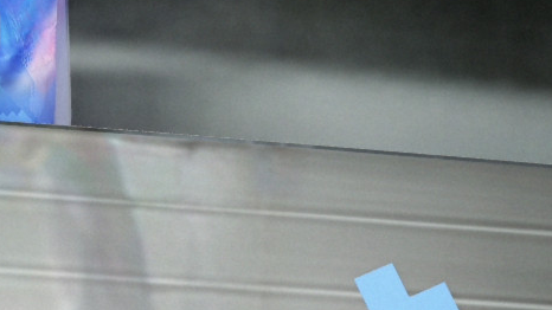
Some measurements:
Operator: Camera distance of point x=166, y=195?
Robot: 7.6 in
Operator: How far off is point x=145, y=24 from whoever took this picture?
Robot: 14.9 in
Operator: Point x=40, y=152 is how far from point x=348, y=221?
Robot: 2.5 in
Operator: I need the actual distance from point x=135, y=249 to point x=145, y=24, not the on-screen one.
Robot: 8.0 in
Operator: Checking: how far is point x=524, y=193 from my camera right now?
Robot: 8.2 in
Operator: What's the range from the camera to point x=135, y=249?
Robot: 7.4 in
